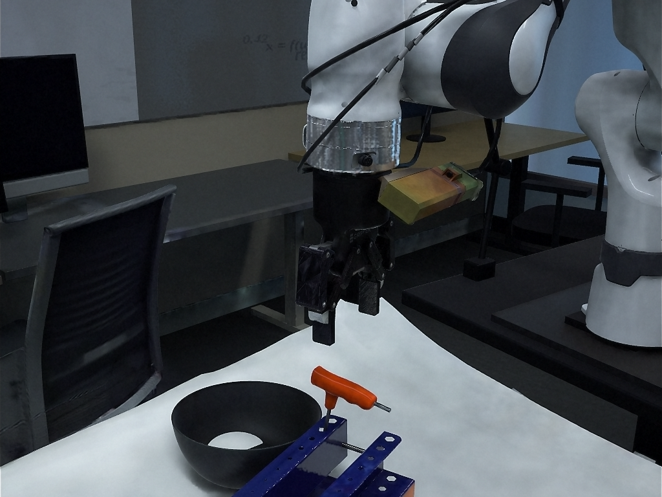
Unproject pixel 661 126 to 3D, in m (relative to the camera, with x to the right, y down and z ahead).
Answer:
(0.447, -0.165, 1.071)

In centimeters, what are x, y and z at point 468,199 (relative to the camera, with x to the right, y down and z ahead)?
(13.5, -4.8, 78.0)

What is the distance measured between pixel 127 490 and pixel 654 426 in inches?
39.01

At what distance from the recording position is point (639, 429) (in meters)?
1.463

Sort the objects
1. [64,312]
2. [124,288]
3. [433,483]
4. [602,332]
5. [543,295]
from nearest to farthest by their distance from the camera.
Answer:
[433,483], [602,332], [543,295], [64,312], [124,288]

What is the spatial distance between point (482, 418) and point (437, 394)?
0.252 feet

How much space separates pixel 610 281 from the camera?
3.865ft

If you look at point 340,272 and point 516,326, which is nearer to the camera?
point 340,272

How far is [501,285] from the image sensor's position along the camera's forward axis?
4.806 feet

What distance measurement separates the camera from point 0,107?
2365 mm

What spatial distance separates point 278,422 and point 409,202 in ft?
1.389

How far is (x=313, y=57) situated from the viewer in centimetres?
69.9

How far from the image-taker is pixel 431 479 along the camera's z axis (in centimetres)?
90.5

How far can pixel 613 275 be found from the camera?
1.171 meters

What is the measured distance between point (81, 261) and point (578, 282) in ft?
3.485

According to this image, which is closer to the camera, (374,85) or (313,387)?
(374,85)

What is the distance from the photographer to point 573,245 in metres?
1.692
